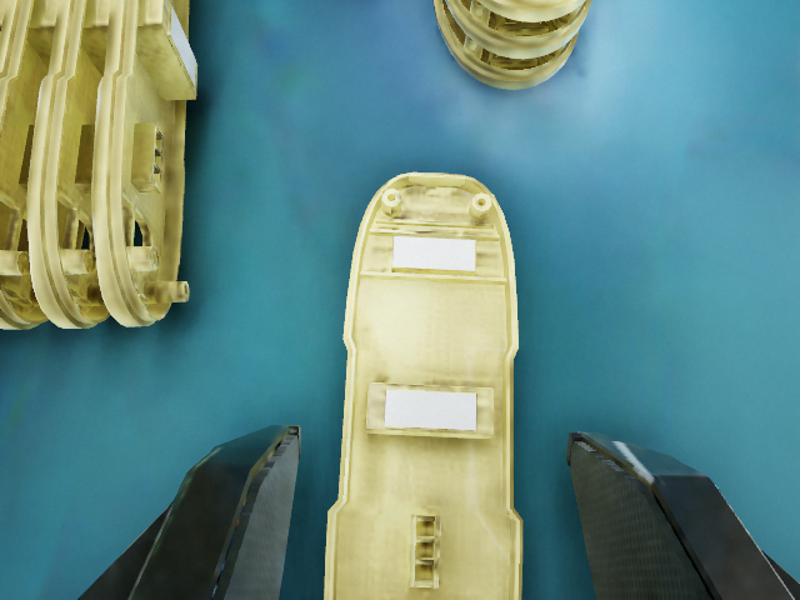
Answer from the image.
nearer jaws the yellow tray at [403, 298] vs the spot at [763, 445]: yellow tray at [403, 298]
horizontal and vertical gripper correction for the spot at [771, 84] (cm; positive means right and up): +7.3, +5.2
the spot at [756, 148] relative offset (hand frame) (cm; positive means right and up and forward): +6.8, +4.0, +5.0
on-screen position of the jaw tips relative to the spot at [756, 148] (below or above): below
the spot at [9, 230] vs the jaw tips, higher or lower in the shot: higher
